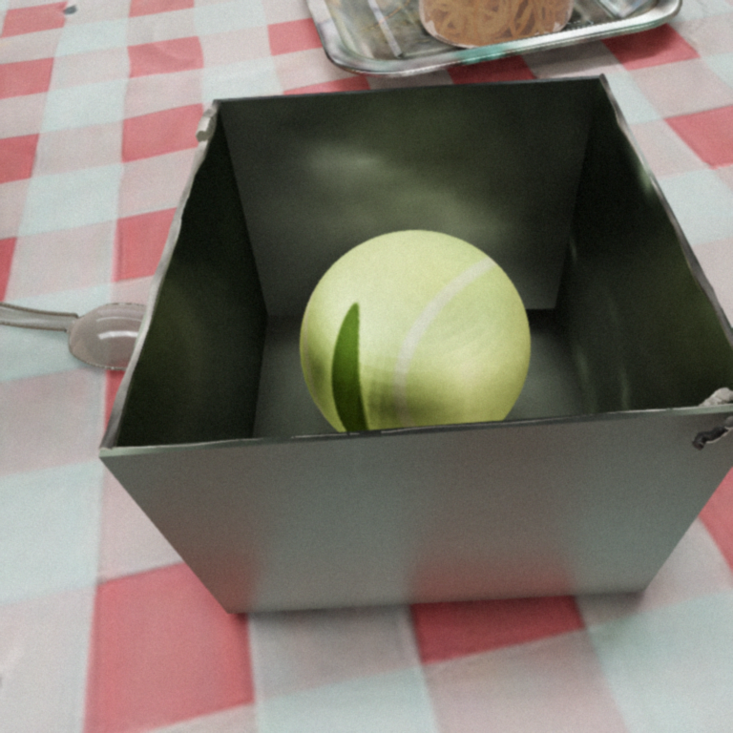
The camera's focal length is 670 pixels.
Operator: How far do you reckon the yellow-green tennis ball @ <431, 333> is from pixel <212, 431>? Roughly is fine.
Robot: 6 centimetres
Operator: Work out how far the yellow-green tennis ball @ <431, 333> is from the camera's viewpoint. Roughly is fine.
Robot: 15 centimetres
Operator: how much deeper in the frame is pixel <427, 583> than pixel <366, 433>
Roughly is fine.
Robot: 5 centimetres
